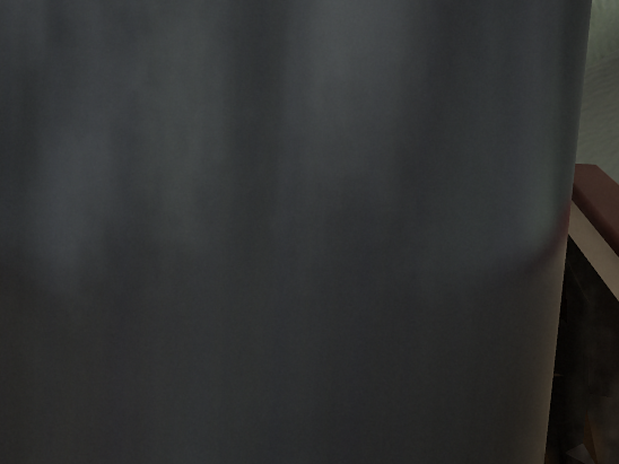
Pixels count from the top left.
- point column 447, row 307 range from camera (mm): 43
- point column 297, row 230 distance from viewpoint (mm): 40
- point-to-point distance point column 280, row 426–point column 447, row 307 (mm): 9
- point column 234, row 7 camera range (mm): 38
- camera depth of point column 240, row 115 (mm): 39
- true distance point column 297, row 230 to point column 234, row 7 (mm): 10
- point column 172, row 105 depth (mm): 39
